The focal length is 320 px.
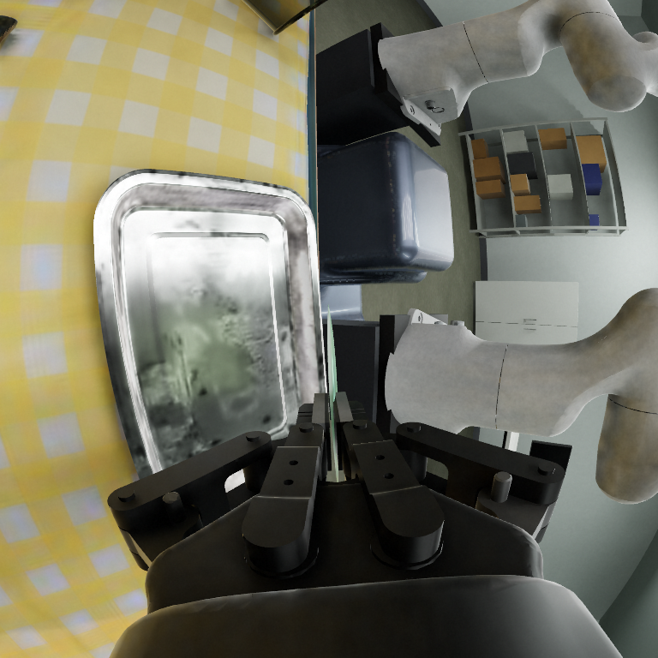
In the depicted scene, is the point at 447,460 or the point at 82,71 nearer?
the point at 447,460

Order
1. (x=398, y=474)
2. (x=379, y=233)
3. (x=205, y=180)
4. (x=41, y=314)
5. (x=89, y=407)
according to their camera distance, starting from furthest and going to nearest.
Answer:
(x=379, y=233) → (x=205, y=180) → (x=89, y=407) → (x=41, y=314) → (x=398, y=474)

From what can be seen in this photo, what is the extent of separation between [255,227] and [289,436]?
7.60 inches

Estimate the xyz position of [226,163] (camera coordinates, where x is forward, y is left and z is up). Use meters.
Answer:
(0.222, 0.081, 0.131)

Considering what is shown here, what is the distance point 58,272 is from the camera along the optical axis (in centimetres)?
13.9

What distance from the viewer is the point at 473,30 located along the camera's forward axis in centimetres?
27.5

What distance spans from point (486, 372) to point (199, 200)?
0.329 metres

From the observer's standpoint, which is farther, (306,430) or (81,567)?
(81,567)

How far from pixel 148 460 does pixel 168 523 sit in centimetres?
12.9

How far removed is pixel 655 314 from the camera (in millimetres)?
202

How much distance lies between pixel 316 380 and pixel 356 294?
0.703m

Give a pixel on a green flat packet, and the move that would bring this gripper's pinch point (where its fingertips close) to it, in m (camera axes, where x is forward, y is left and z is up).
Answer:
(331, 355), offset (-0.015, 0.000, 0.030)

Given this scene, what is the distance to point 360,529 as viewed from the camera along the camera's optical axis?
0.060 m

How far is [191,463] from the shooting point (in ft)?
0.279

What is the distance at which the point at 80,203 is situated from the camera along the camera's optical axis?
14.4 centimetres

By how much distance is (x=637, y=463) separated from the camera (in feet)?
0.666

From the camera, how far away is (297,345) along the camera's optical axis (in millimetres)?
289

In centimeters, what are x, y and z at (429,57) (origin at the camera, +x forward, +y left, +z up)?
(33.2, -14.6, 39.4)
